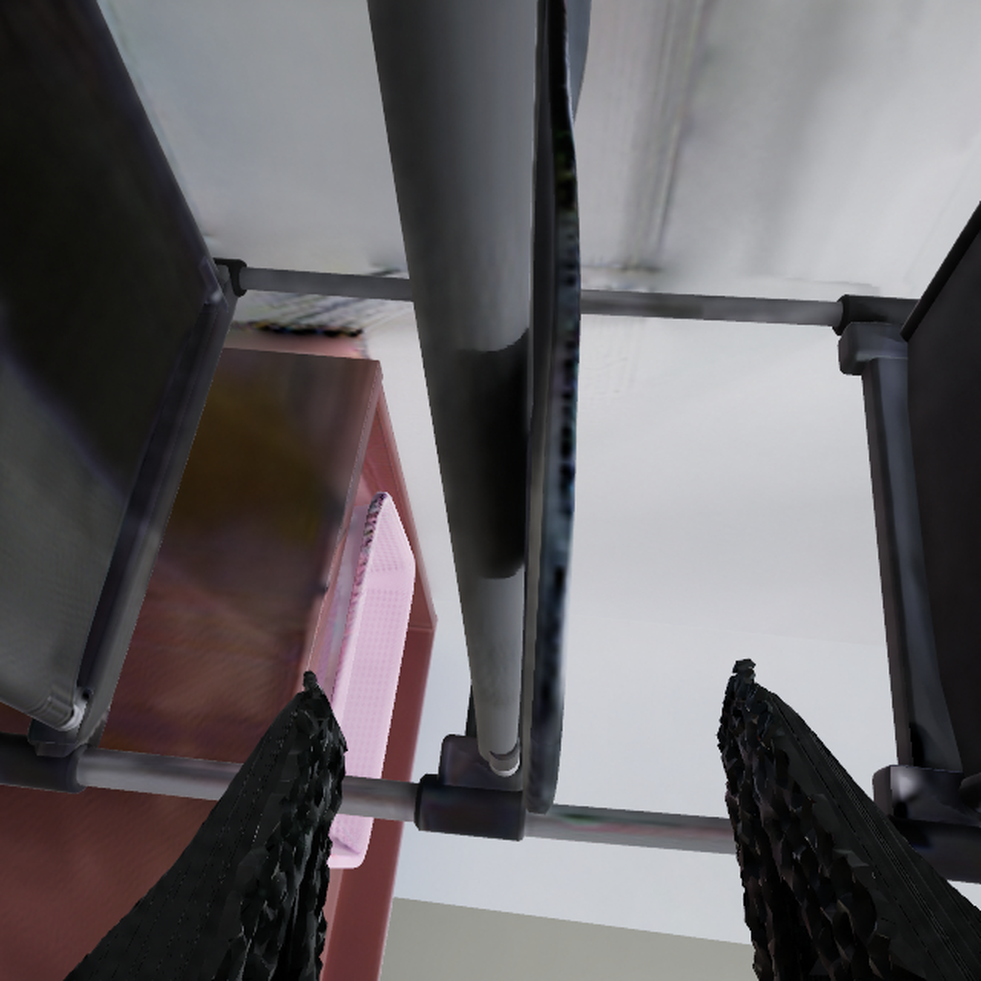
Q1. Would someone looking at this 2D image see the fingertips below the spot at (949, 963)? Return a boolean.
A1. False.

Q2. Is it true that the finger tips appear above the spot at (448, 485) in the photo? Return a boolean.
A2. False.

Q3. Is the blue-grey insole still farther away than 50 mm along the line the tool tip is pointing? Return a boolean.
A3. true

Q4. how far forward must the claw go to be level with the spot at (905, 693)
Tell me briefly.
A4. Approx. 147 mm.

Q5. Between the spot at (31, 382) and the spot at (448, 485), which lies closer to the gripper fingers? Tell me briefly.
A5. The spot at (448, 485).

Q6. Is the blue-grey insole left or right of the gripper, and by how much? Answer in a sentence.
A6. It comes to 6 mm right.

